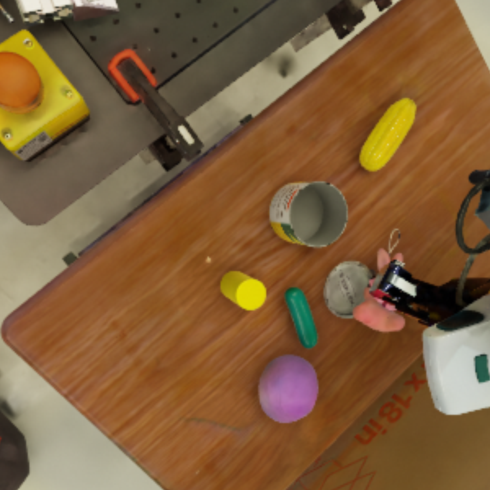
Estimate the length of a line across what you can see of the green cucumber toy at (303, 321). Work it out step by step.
True size ≈ 7.1 cm
Opposite edges: (291, 287), (312, 347)
Size in pixels = √((312 − 291)² + (347 − 287)²) = 64 px
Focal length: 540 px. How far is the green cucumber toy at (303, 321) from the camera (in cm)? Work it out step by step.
Depth = focal length × true size / size in pixels = 540 × 7.1 / 64 = 59.9 cm
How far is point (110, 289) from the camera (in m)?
0.520
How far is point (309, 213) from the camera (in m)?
0.586
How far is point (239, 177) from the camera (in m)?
0.552
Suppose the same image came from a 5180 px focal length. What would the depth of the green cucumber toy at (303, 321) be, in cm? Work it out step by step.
Depth = focal length × true size / size in pixels = 5180 × 7.1 / 64 = 574.7 cm
